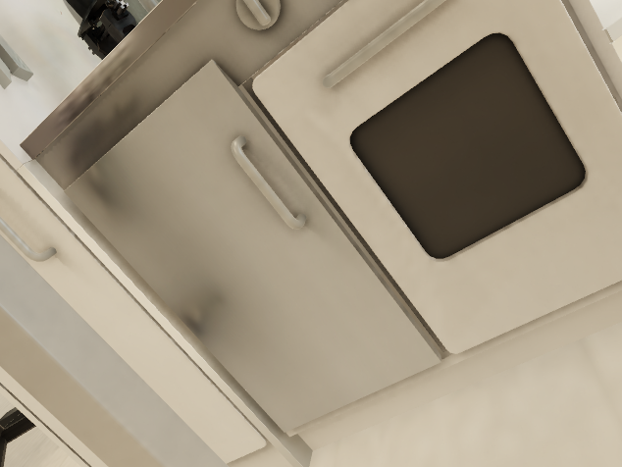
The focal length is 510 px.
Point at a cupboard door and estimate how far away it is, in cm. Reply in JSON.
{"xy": [231, 242], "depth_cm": 51.7}
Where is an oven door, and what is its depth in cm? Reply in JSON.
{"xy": [489, 194], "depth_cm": 45.5}
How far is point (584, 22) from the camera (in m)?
0.392
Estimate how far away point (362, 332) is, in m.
0.536
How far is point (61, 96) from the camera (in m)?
0.614
